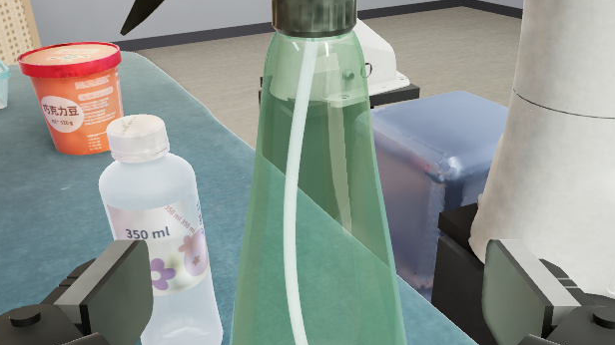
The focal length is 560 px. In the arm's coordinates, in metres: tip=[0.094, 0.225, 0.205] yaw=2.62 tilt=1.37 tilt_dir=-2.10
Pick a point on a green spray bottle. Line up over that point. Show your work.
Green spray bottle: at (310, 223)
Spot straight below the gripper: below the picture
Error right in the picture ≈ -0.002 m
Error up in the picture ≈ 0.050 m
Picture right, in the arm's axes = (cos(yaw), sin(yaw)) = (cos(2.62), sin(2.62)) = (-0.867, 0.498)
Picture up, in the arm's axes = (-sin(yaw), cos(yaw)) = (-0.498, -0.867)
Move = error right * picture right + error up * picture up = -0.002 * (-0.867, 0.498) + 0.050 * (-0.498, -0.867) = (-0.023, -0.044) m
Target = tip + move = (0.094, 0.225) + (-0.023, -0.044) = (0.071, 0.181) m
Length of the move = sqrt((-0.023)^2 + (-0.044)^2) = 0.050 m
Lined up to begin with (within 0.02 m)? 0.050 >= 0.02, so no
